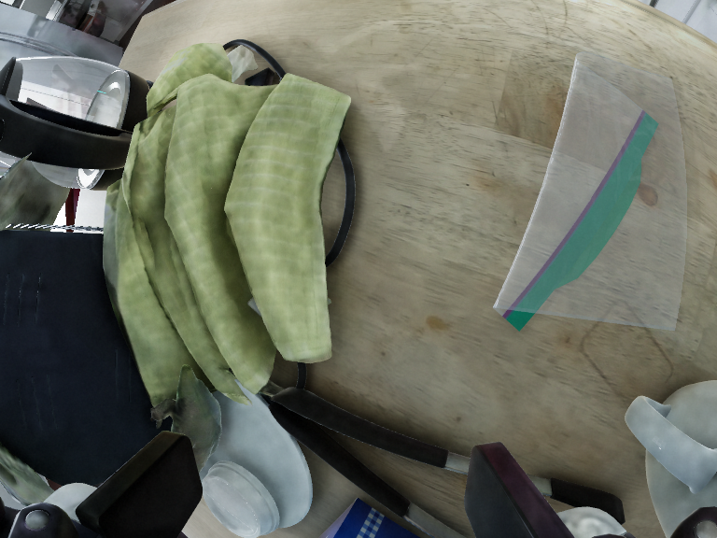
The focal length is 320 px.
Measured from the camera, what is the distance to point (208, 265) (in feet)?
0.635

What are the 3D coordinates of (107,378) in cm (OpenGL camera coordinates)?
(-20.2, -8.9, -19.3)

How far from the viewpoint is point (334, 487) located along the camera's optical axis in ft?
0.722

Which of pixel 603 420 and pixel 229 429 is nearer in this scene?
pixel 603 420

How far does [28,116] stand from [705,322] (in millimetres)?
506

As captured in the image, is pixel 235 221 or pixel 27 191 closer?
pixel 235 221

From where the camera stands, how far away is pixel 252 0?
0.804ft

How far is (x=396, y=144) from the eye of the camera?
7.64 inches

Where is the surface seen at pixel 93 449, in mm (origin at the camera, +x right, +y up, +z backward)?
(-216, -148, -169)

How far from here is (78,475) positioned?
148 millimetres

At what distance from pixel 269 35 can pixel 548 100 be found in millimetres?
242

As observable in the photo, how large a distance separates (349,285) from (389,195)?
6.3 cm

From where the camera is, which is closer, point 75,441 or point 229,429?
point 75,441

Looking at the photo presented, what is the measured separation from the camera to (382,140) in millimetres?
198

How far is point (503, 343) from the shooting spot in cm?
17.2

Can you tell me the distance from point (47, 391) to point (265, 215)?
21.1cm

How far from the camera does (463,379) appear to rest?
0.597ft
